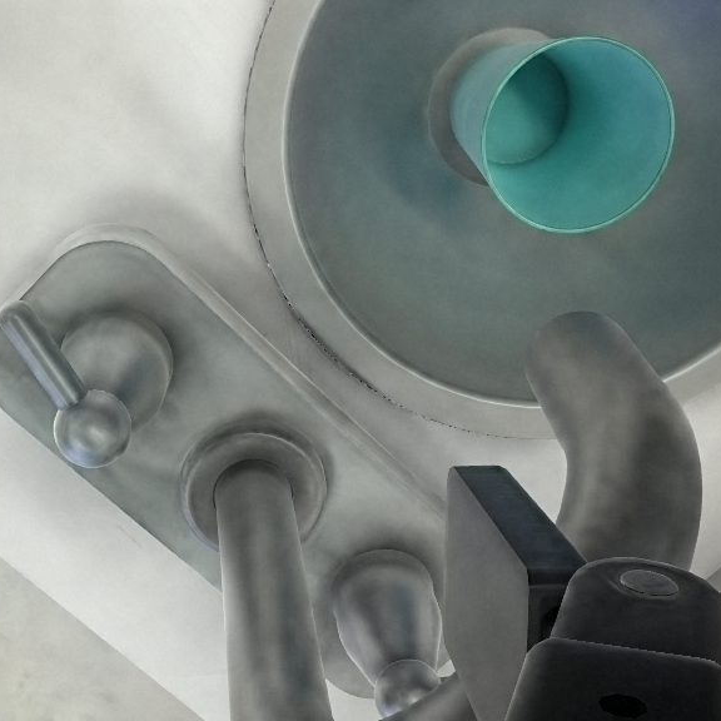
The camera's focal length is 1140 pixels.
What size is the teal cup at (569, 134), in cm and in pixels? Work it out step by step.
Actual size ≈ 5.7 cm
Endpoints: (460, 146), (674, 124)
Size in the image = √((674 - 460)² + (146 - 124)²) = 215 px
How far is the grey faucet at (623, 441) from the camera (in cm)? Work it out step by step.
Actual size ≈ 1.9 cm
Endpoints: (564, 453), (692, 428)
Size in the image = √((692 - 564)² + (453 - 428)²) = 130 px
Depth = focal length · actual size / size in the image = 1140 · 1.9 / 130 = 16.7 cm
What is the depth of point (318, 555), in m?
0.311
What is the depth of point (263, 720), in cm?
19.5
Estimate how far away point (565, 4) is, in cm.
33.5
